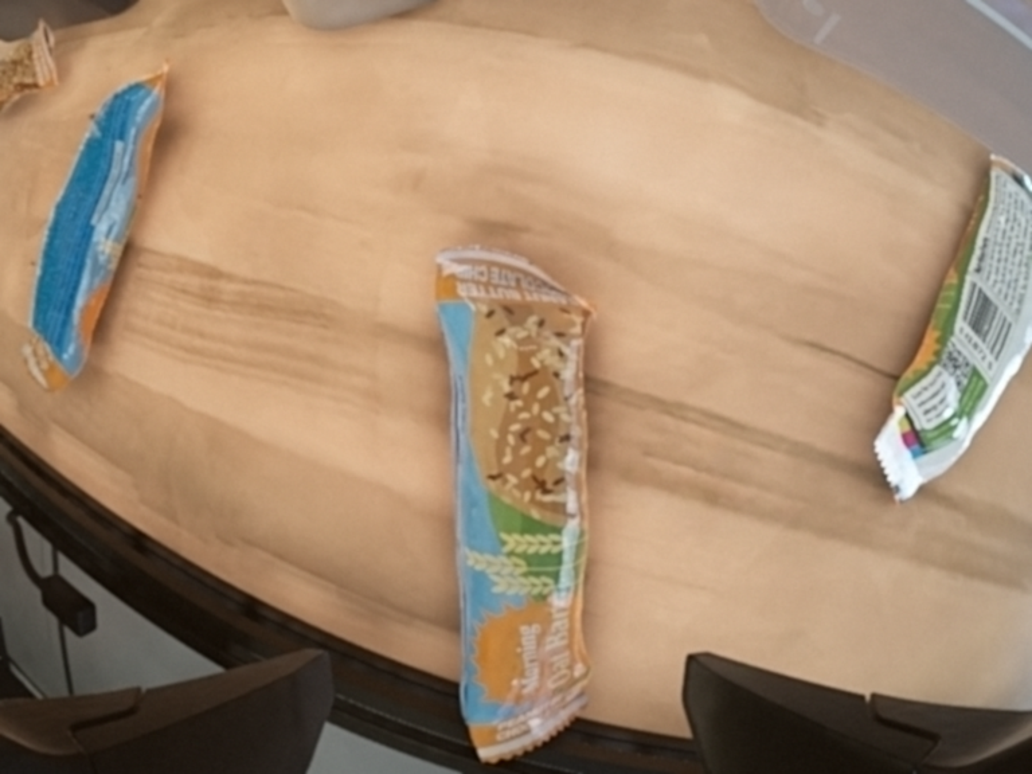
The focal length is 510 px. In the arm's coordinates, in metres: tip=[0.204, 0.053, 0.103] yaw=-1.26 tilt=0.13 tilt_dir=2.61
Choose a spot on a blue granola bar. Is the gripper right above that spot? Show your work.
Blue granola bar: pixel (93, 229)
Spot straight below the gripper: (523, 608)
Offset right in the image: about -0.146 m
Offset up in the image: about 0.102 m
Image right, in the arm's axes = (cos(yaw), sin(yaw)) = (cos(-1.26), sin(-1.26)) = (0.306, -0.952)
Image up, in the arm's axes = (-sin(yaw), cos(yaw)) = (0.952, 0.306)
Move = offset right * image right + offset up * image up = -0.146 * (0.306, -0.952) + 0.102 * (0.952, 0.306) = (0.052, 0.170) m
Target = tip + move = (0.204, 0.053) + (0.052, 0.170) = (0.256, 0.223) m
Length of the move = sqrt(0.052^2 + 0.170^2) = 0.178 m
Lined up (within 0.02 m)? 0.178 >= 0.02, so no
